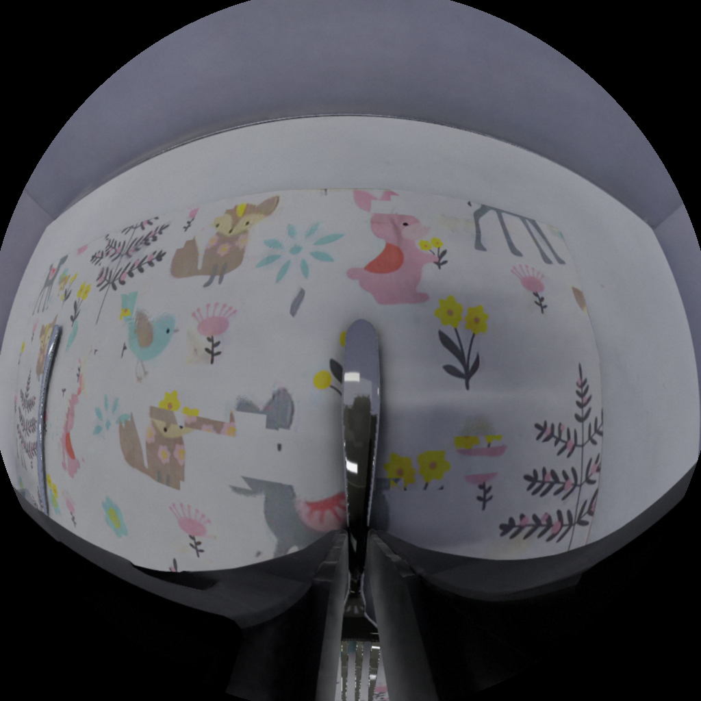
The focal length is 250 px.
Estimate the true distance between the spot at pixel x=165, y=430 and the silver fork at pixel x=356, y=389. Reply in plain English.

As the crow flies, the spot at pixel x=165, y=430 to the silver fork at pixel x=356, y=389 is 0.094 m.

Estimate the true distance between the spot at pixel x=537, y=259 and the spot at pixel x=132, y=465. Reply in plain English.

As the crow flies, the spot at pixel x=537, y=259 to the spot at pixel x=132, y=465 is 0.257 m.

Estimate the true distance between the spot at pixel x=552, y=398 and the spot at pixel x=296, y=388. Reply in plain English.

As the crow flies, the spot at pixel x=552, y=398 to the spot at pixel x=296, y=388 is 0.120 m.

Estimate the true distance between the spot at pixel x=346, y=361 and the spot at pixel x=259, y=434. Reply in plain English.

As the crow flies, the spot at pixel x=346, y=361 to the spot at pixel x=259, y=434 is 0.046 m.

Give the depth of the silver fork at pixel x=356, y=389 relative to the camera. Reply in plain English.

The silver fork at pixel x=356, y=389 lies at roughly 0.089 m from the camera.

